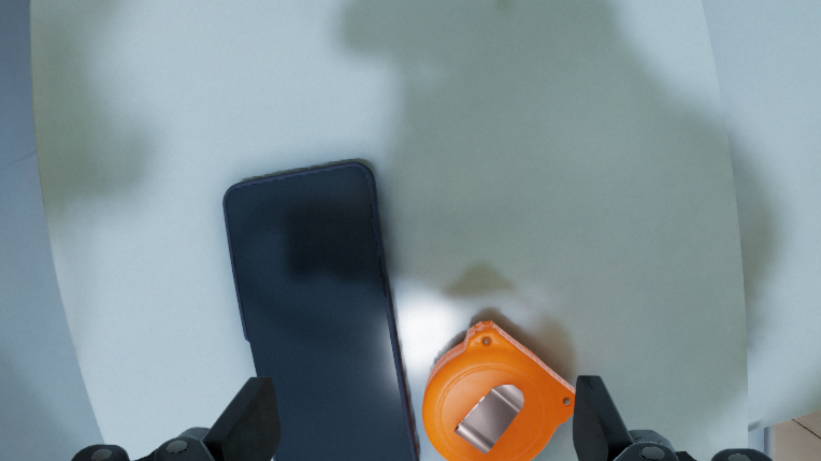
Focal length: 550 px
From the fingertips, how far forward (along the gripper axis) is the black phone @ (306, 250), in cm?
10.8 centimeters
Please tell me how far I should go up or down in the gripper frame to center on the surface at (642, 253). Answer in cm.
up 1.2 centimeters
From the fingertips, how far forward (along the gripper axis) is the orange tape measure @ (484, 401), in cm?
7.9 centimeters
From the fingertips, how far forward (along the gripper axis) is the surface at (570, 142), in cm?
13.0 centimeters
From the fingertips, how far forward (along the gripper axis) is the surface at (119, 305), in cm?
11.3 centimeters
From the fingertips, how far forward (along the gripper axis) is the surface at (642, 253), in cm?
12.3 centimeters
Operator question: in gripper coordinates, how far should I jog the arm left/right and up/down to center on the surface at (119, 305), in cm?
left 19.0 centimeters and down 1.0 centimeters
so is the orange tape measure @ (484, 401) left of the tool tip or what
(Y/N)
N
